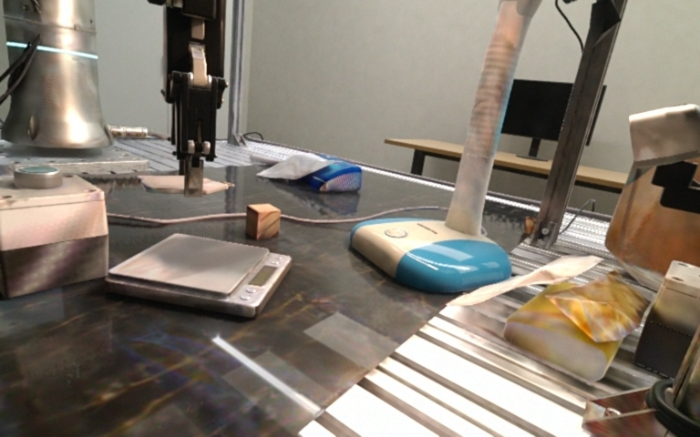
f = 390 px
<question>quick check: pixel (373, 231) or the silver digital scale @ (211, 285) closer to cam?</question>
<answer>silver digital scale @ (211, 285)</answer>
<question>Not the pixel distance, the real one: how far is the flat whitish packet @ (160, 184) from the silver digital scale @ (211, 285), in millimetres?</question>
<answer>144</answer>
<question>How far does the camera sit from the small wooden cube @ (257, 221), in millimetres?</question>
<answer>448</answer>
<question>Straight-line distance, the small wooden cube @ (257, 221) to pixel (413, 254), in millimetres?</question>
<answer>182</answer>
<question>Is it more than 300 millimeters from the camera to the blue tissue pack @ (297, 165)?</question>
<answer>Yes</answer>
<question>What's the camera depth reading for the flat whitish packet @ (160, 184), in millimetres?</question>
<answer>385</answer>
